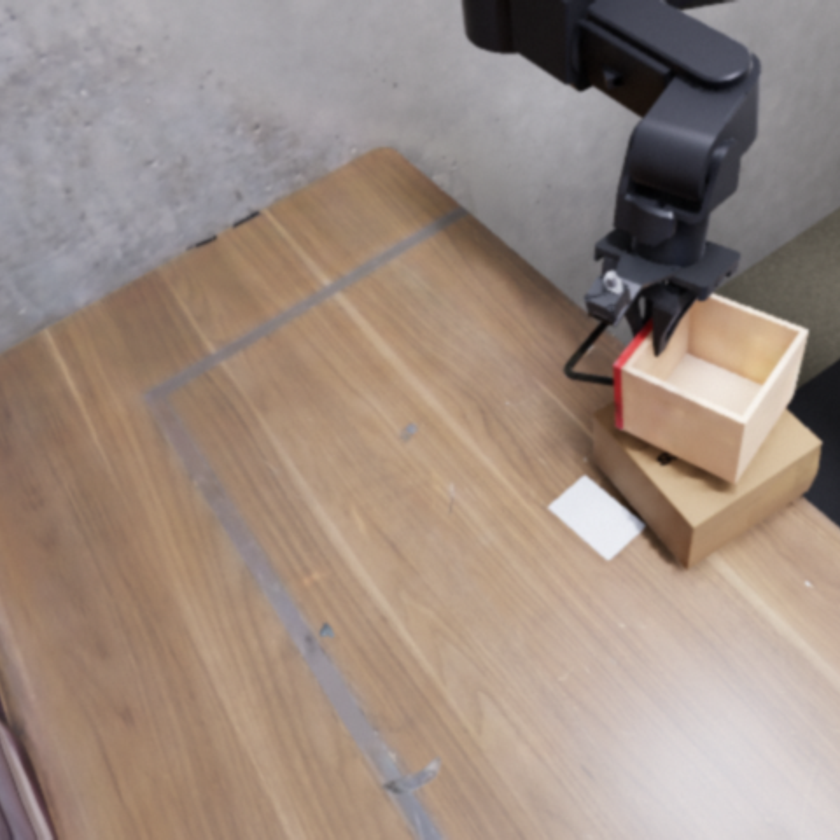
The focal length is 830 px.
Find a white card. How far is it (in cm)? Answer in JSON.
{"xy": [618, 525], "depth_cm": 82.8}
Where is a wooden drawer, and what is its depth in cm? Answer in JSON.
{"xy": [732, 377], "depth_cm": 77.7}
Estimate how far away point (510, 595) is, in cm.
80.4
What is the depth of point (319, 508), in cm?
89.6
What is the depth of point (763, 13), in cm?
160.3
